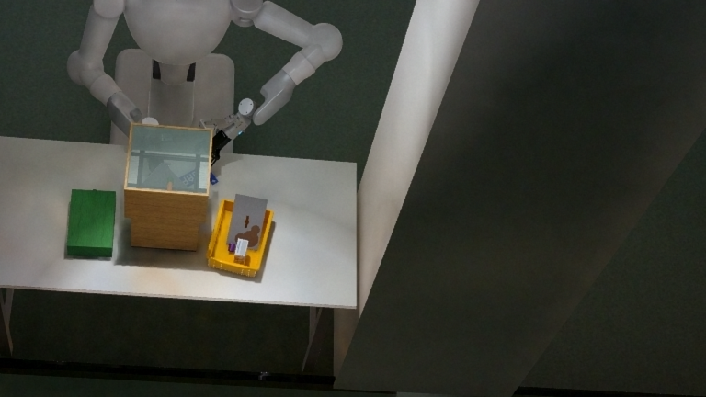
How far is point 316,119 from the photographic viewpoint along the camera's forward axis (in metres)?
5.710

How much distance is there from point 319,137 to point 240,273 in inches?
51.27

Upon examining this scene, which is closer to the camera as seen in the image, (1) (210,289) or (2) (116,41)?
(1) (210,289)

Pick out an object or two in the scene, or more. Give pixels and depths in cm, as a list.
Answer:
- flat rectangular panel [241, 212]: 453.7 cm

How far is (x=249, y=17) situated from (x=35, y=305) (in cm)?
147.3

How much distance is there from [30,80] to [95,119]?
32.9 centimetres

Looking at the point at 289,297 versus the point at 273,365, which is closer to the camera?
the point at 289,297

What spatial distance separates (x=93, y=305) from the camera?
516.3 cm

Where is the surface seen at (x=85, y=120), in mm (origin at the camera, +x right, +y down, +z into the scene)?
(-1109, -323, 5545)

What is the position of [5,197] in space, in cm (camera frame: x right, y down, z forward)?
(-117.5, -0.5, 451.1)

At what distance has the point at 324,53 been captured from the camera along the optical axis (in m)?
4.522

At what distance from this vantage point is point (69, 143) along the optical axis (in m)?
4.643

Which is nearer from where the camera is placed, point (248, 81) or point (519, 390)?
point (519, 390)

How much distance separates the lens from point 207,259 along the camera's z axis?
14.794ft

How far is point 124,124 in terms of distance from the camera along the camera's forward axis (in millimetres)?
4536

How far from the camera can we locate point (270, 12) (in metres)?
4.530

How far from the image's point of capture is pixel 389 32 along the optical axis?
598.4cm

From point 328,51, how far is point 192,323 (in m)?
1.303
